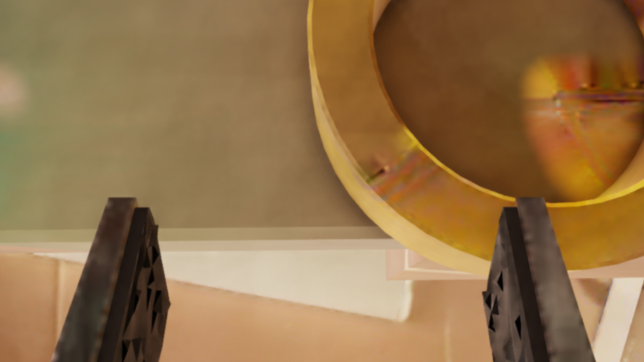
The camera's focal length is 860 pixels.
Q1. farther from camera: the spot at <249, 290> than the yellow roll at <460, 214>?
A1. yes

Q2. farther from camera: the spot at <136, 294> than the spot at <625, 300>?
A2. no

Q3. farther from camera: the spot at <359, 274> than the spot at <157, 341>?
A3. yes

